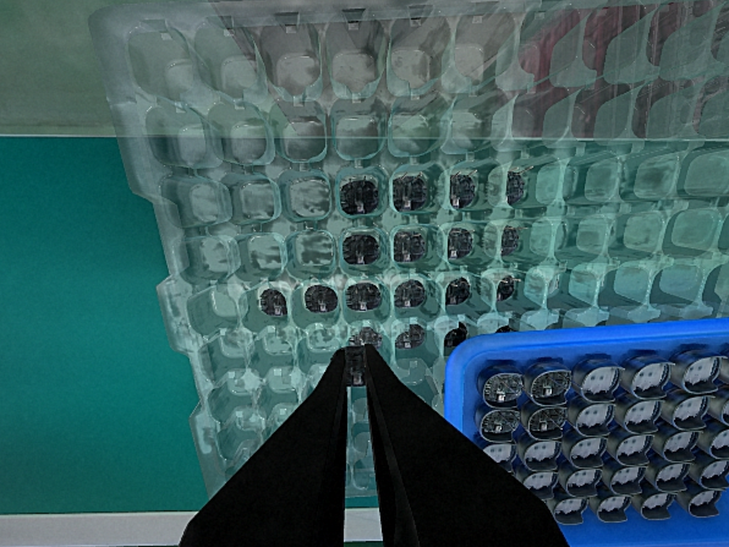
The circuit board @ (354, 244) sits 17.9 centimeters from the camera.
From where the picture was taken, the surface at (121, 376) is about 19.1 centimeters away.
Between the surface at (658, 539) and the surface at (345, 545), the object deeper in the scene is the surface at (345, 545).
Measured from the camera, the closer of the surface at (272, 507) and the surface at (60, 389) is the surface at (272, 507).
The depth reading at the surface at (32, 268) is 17.0 centimeters.
